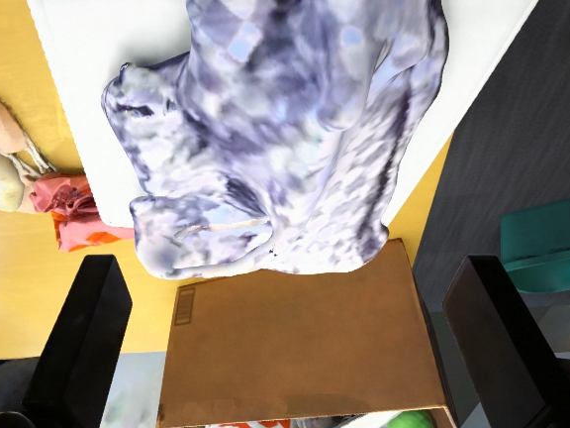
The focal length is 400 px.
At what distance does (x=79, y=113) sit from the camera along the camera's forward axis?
10.36 inches

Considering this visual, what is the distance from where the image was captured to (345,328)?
0.634 meters

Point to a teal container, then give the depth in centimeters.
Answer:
(553, 249), 175.0 centimeters

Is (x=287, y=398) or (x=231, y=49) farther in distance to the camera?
(x=287, y=398)

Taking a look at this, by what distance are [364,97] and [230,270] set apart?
0.608ft

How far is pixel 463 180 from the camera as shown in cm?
171.7

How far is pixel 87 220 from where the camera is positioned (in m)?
0.517

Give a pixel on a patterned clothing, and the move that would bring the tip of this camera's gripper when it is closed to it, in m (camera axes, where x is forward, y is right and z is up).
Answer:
[220, 157], offset (0.121, -0.039, 0.042)

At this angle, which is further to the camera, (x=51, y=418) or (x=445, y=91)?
(x=445, y=91)

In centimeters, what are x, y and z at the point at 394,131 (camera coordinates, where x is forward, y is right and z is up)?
(25.7, 6.9, 5.3)

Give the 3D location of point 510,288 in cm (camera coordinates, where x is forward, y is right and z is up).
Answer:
(9.1, 5.0, -1.7)

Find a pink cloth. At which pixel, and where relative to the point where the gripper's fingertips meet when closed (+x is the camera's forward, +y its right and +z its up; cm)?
(82, 231), offset (40.8, -27.6, -1.6)

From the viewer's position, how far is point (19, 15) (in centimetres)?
36.0

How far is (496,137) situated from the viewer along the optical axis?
1.522 meters

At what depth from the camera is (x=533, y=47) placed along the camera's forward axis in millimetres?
1231

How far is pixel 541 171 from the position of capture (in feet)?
5.540

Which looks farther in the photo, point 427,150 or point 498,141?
point 498,141

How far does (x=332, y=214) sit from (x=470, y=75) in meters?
0.136

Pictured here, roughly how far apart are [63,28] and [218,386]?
23.35 inches
